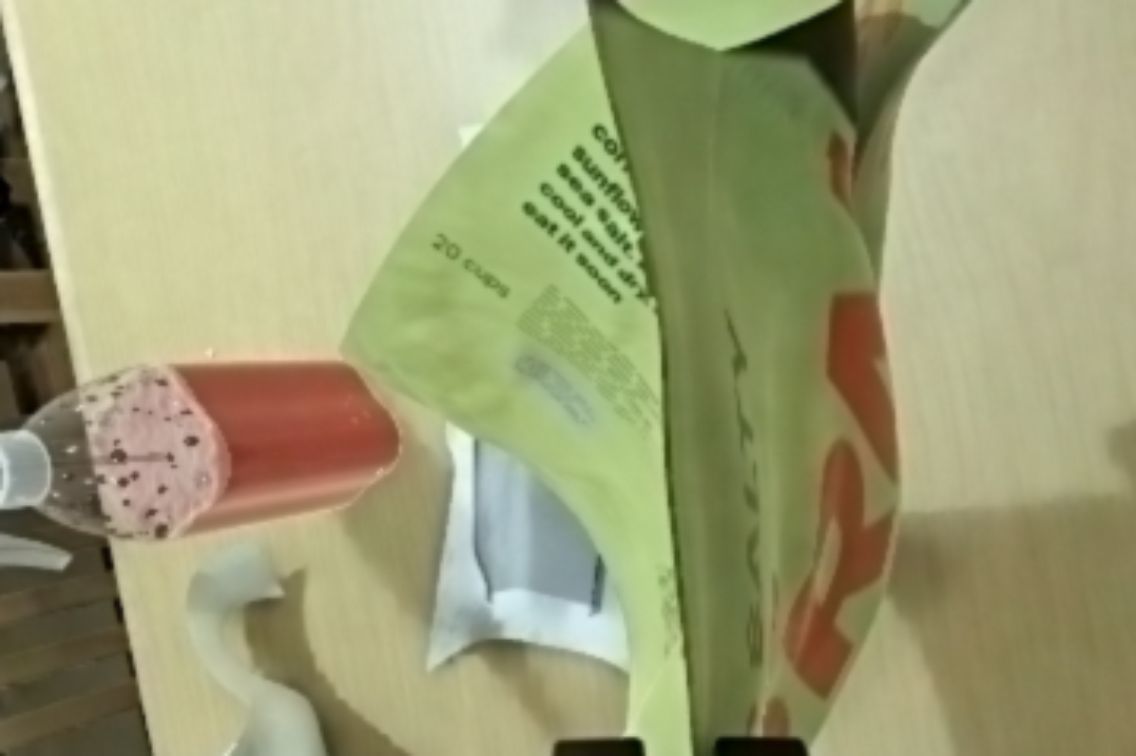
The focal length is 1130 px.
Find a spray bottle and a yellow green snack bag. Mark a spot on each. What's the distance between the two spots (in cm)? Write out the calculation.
Spray bottle: at (162, 476), depth ~ 49.5 cm
Yellow green snack bag: at (618, 346), depth ~ 29.5 cm
Gap across the image ~ 20.3 cm
Depth gap = 49.5 - 29.5 = 20.0 cm
Distance = sqrt(gap across the image**2 + depth gap**2) = sqrt(20.3**2 + 20.0**2) = 28.5 cm
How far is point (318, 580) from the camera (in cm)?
66.8
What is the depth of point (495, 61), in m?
0.570
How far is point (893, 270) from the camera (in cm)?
48.7
